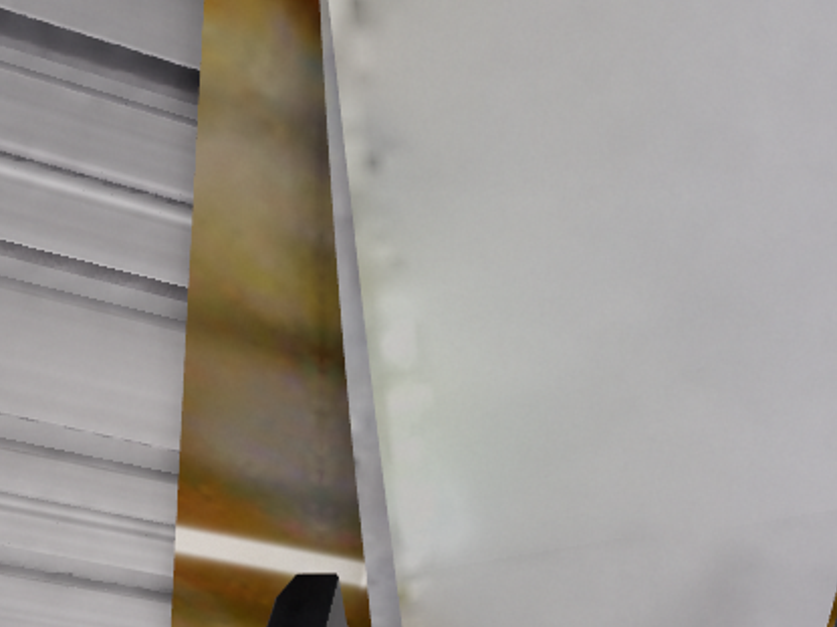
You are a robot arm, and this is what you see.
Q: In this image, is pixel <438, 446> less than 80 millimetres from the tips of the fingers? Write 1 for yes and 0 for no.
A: 1
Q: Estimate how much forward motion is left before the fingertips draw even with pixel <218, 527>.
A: Approx. 40 millimetres
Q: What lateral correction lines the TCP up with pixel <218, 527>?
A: Left: 82 millimetres
